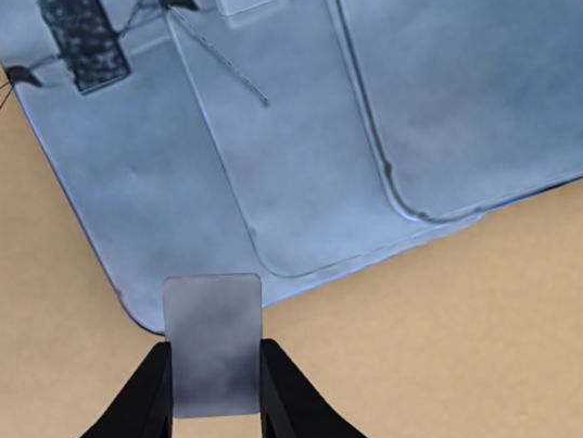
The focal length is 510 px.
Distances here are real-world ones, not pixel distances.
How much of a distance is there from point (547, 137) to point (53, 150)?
0.149m

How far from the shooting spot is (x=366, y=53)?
14.8 centimetres

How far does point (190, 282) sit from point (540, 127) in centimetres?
11.8

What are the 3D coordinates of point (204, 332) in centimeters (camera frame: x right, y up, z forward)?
(-1.9, -2.4, 11.0)

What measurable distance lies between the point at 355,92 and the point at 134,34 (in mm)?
66

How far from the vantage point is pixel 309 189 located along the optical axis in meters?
0.158

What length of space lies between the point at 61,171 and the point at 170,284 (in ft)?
0.215

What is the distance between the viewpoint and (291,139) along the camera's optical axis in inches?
6.04

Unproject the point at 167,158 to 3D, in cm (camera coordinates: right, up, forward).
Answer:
(-3.8, 1.9, 15.1)

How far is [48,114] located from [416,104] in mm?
108

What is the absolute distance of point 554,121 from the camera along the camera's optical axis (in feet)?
0.533

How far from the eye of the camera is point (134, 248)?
6.13 inches

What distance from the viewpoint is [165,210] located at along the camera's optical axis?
0.507ft

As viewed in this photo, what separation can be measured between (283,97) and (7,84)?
8.0 centimetres

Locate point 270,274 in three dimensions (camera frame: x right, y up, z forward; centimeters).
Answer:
(-0.7, -1.7, 16.4)

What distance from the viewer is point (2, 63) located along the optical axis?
0.450 ft

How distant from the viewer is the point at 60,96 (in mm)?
142

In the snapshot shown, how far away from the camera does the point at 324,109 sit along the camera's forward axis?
0.153 m
